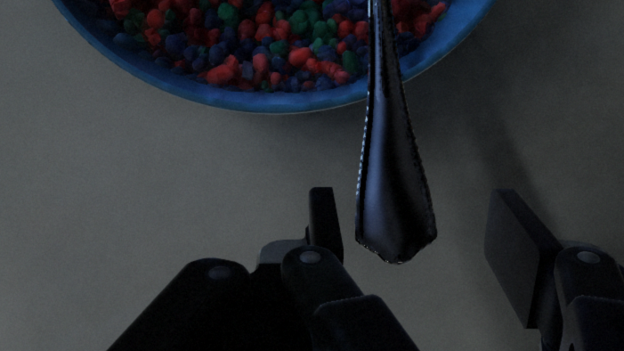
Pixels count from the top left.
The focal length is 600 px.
Does pixel <401, 40> sit beyond the 29 cm mark from the camera? (Y/N)
N
What distance separates the gravel at <165, 32> from the camera?
around 21.0 cm
What distance is there between the gravel at <165, 32> and the blue bowl at <122, 57>?
around 2.2 cm
